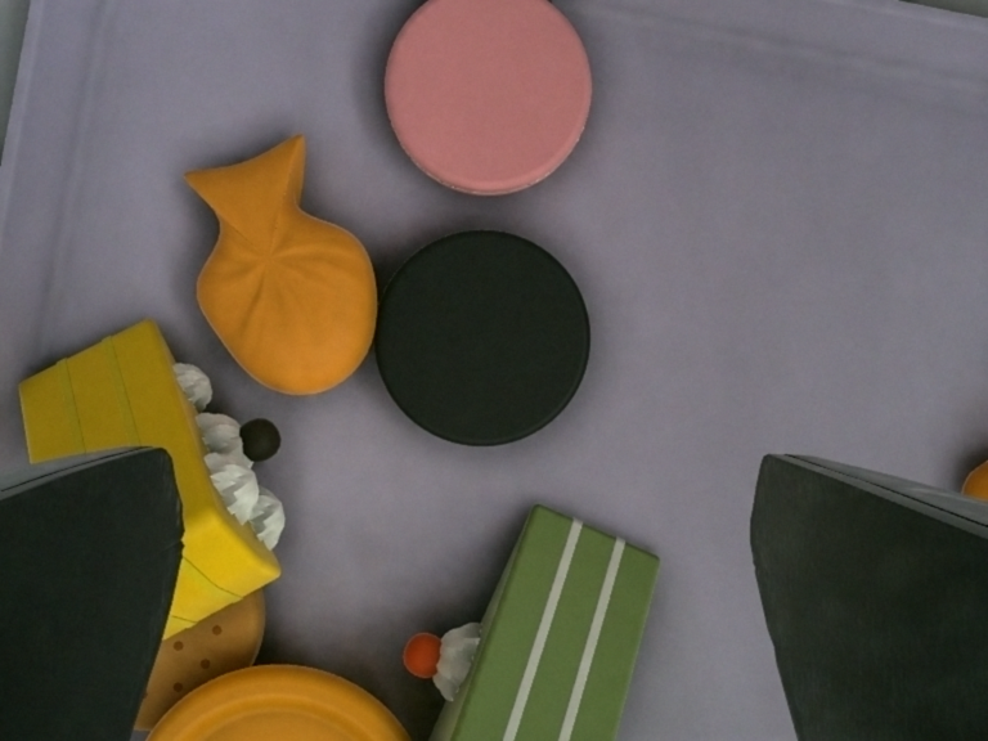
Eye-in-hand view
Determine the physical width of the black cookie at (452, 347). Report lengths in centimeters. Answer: 4.7
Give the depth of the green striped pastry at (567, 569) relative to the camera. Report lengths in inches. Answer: 8.4
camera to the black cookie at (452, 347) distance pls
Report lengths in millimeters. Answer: 210
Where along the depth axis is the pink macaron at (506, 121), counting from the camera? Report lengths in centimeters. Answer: 21.0
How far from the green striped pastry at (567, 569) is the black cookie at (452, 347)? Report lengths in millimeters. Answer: 54
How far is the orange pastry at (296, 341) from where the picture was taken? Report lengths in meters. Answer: 0.203
